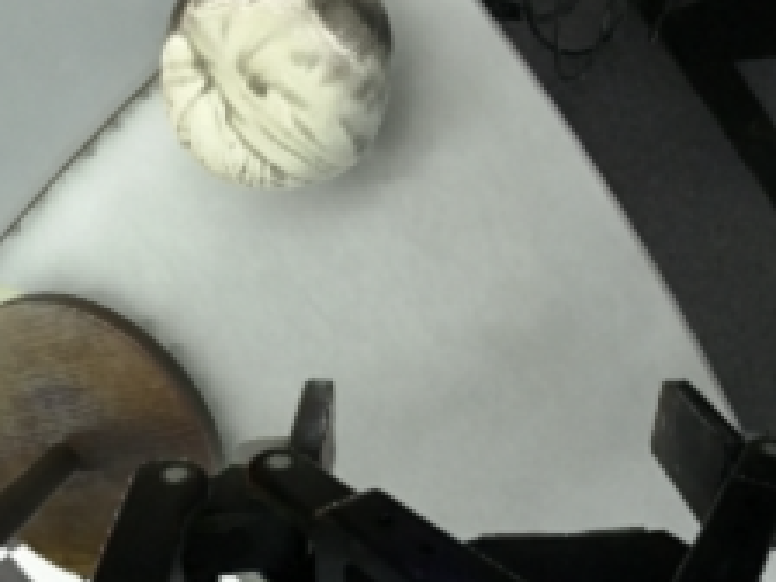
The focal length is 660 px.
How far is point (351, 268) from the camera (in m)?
0.273
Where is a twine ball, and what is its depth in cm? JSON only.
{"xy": [278, 67], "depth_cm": 18.6}
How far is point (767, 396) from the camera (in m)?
0.994
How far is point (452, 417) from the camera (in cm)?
28.4
